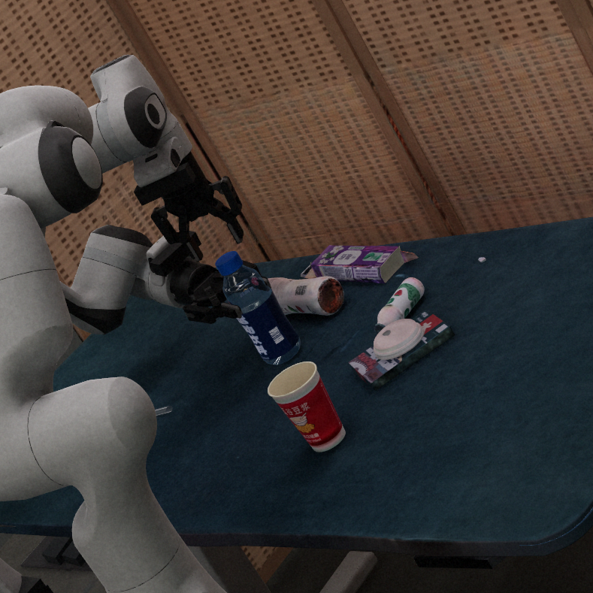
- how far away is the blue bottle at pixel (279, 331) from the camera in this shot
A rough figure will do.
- ~2.6 m
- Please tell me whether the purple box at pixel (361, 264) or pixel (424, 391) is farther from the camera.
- The purple box at pixel (361, 264)
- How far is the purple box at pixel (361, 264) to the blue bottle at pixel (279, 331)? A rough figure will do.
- ~0.2 m
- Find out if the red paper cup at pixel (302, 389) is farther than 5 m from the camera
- No
